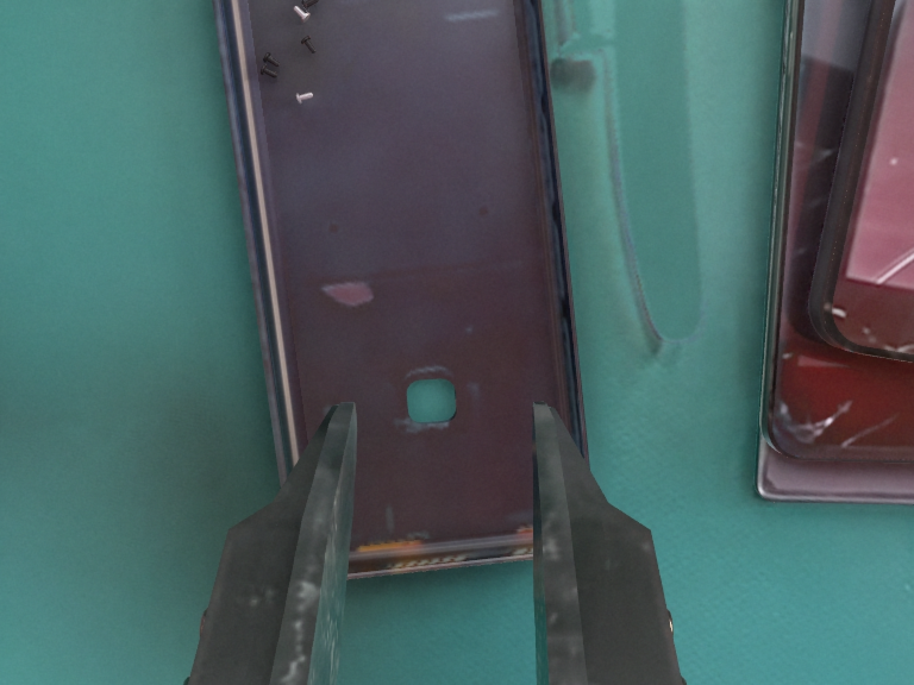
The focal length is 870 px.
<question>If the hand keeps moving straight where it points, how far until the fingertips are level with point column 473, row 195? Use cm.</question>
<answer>8.3 cm</answer>
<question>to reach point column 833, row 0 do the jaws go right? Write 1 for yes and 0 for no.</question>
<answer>1</answer>
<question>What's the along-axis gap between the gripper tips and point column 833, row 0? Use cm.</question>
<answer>9.4 cm</answer>
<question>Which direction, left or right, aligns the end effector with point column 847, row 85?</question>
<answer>right</answer>
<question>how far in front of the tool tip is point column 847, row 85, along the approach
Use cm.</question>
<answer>8.5 cm</answer>
